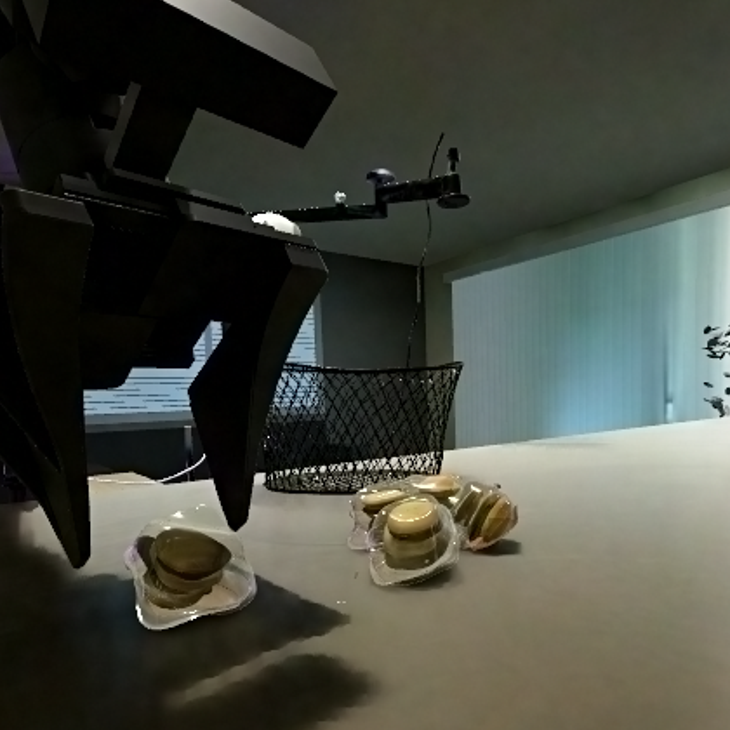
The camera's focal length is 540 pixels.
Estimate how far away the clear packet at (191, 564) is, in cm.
19.1
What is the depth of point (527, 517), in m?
0.342
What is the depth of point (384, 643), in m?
0.172
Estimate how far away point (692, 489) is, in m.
0.417
